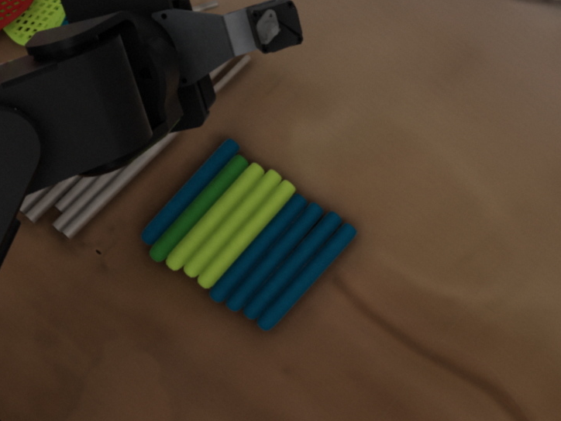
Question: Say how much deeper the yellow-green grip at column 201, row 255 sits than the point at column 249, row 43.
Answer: 165 millimetres behind.

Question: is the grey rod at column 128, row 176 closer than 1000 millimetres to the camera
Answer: Yep

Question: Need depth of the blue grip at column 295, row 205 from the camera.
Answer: Around 811 millimetres.

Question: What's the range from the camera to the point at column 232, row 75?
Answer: About 842 millimetres from the camera.

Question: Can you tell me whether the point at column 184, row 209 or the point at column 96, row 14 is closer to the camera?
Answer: The point at column 96, row 14, I think.

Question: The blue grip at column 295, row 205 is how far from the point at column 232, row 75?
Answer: I'd say 116 millimetres.

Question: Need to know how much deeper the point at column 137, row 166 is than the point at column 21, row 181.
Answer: Approximately 287 millimetres.

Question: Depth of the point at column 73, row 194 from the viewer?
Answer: 810 millimetres or so.

